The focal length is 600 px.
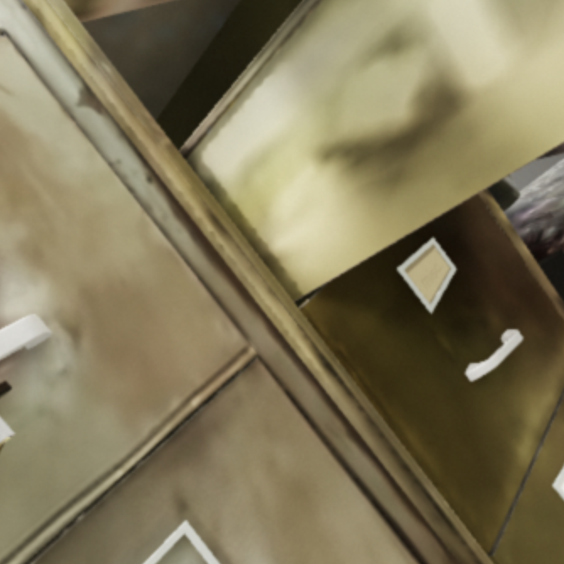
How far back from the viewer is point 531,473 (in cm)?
65.9

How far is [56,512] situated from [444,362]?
0.413 metres

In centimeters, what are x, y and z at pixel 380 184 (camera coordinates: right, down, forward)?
(7.8, -7.5, 46.2)

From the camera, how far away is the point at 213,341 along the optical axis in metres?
0.515

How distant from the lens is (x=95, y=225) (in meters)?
0.497

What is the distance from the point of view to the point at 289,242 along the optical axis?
0.557 m

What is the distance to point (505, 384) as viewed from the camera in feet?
2.278

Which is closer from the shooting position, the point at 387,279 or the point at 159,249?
the point at 159,249

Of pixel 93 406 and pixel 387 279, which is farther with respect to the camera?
pixel 387 279

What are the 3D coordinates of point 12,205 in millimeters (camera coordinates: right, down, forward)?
(-194, -55, 469)

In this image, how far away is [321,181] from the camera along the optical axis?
49.7 cm

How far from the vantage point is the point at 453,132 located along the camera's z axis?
1.322 feet

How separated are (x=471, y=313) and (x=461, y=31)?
1.341ft

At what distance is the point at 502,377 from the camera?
0.695m

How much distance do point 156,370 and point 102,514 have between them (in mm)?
109

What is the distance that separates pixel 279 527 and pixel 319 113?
0.335 metres
